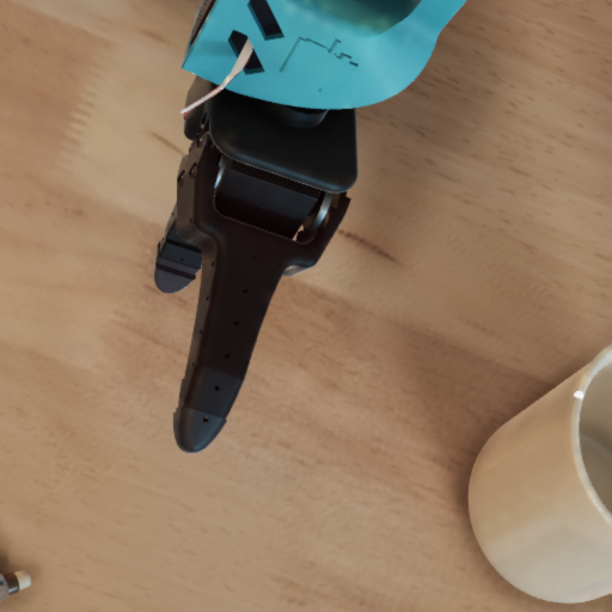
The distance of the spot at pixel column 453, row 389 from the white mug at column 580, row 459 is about 11.1 centimetres.
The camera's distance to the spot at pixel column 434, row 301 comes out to 82.6 centimetres.
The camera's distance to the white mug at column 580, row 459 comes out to 71.2 centimetres.
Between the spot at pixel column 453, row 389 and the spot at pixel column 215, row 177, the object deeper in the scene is the spot at pixel column 453, row 389.
